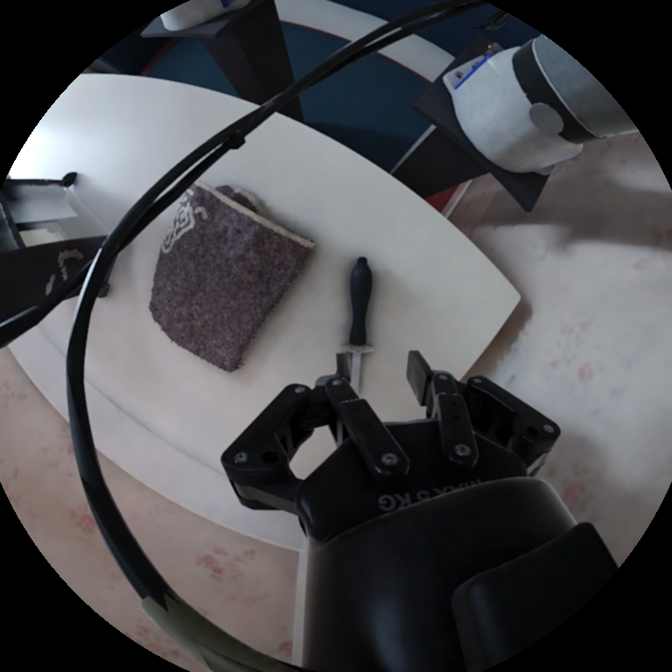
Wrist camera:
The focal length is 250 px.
### Estimate the true distance between the spot at pixel column 311, row 476 and the sharpening steel located at column 359, row 303. Use a full sentence.
Measured point to point, the spot at pixel column 311, row 476 and the sharpening steel located at column 359, row 303 are 8.5in apart.

### depth from camera for the grey purple towel located at column 252, row 264
Use a full sentence.
The camera sees the grey purple towel located at column 252, row 264 at a depth of 9.3in.

### is the sharpening steel located at column 359, row 303 further away than 4in from cam
Yes.

### Which one is closer to the lens, the spot at pixel column 259, row 389 or the spot at pixel column 311, row 476, in this image? Use a full sentence.
Between the spot at pixel column 259, row 389 and the spot at pixel column 311, row 476, the one closer to the camera is the spot at pixel column 311, row 476.

### The grey purple towel located at column 252, row 264 from the spot at pixel column 364, row 327, distance? Use a full sentence.
Measured point to point, the grey purple towel located at column 252, row 264 and the spot at pixel column 364, row 327 are 5.5in apart.

### Depth comparison between the spot at pixel column 265, row 479 and the spot at pixel column 414, row 255: which is farther? Use a full sentence.
For the spot at pixel column 265, row 479 versus the spot at pixel column 414, row 255, the deeper object is the spot at pixel column 414, row 255.

